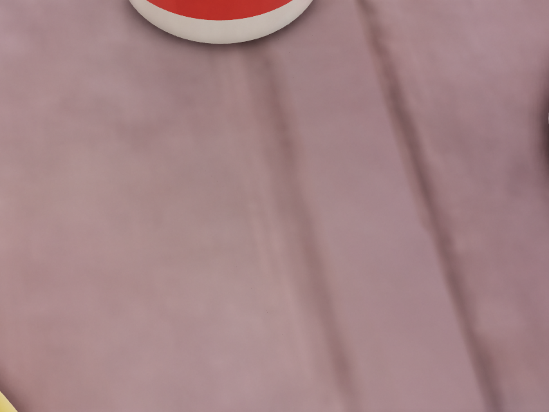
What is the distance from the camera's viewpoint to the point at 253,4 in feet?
0.67

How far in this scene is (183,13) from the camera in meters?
0.21

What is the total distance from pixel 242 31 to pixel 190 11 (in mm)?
14

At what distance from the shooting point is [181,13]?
207mm

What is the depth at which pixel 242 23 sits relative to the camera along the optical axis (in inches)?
8.28

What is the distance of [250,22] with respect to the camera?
21.1 centimetres

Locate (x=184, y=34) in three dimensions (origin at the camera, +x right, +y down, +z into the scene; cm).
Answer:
(-2.1, -4.0, 21.6)

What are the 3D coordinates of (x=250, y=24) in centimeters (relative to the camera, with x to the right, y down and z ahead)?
(-0.6, -4.1, 21.1)

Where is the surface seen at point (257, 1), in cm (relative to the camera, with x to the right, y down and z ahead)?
(-0.4, -4.5, 20.3)

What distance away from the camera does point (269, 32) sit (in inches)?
8.59

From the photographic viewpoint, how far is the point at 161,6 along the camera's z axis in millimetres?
208

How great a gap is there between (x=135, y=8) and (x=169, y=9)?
1.7cm

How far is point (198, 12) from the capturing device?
20.5 centimetres

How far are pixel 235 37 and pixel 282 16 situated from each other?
1.2 cm

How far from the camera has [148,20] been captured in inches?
8.63
